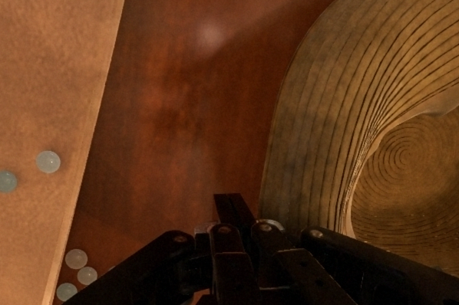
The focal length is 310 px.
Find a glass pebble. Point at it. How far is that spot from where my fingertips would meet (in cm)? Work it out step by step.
Where the fingertips would meet: pixel (225, 210), depth ≈ 17.1 cm
Glass pebble: pixel (3, 178), depth ≈ 24.6 cm
Forward = object depth - fingertip depth = 24.6 - 17.1 = 7.5 cm
Right of the fingertips ≈ -16.7 cm
Down from the fingertips ≈ -1.2 cm
Straight-line distance = √(forward² + right² + down²) = √(7.5² + (-16.7)² + (-1.2)²) = 18.3 cm
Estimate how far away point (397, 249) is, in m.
0.268
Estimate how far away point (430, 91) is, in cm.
16.1
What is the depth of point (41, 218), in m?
0.269
